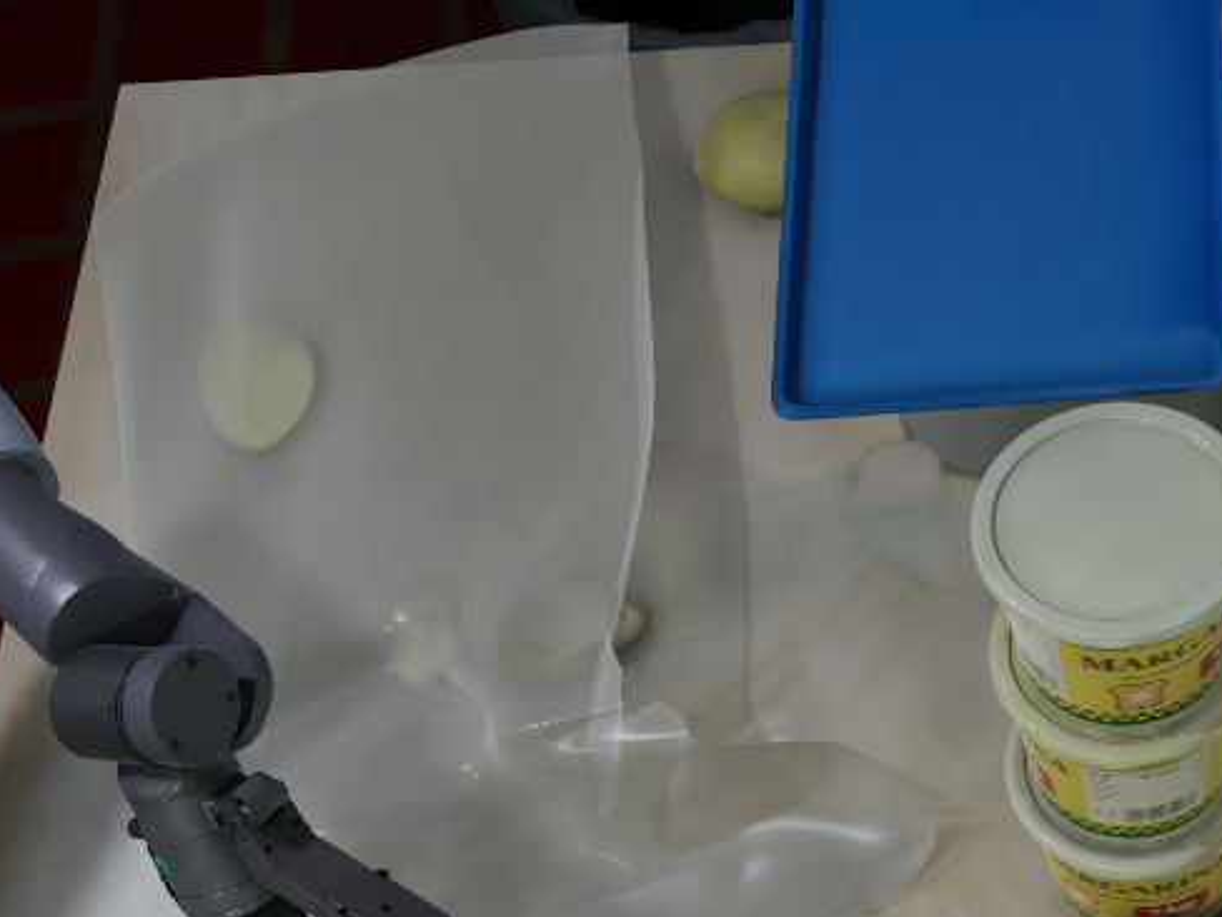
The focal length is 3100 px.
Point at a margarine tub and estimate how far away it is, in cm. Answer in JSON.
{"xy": [1093, 612], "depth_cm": 146.1}
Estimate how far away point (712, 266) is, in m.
2.047
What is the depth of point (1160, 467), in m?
1.506
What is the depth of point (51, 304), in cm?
324.8
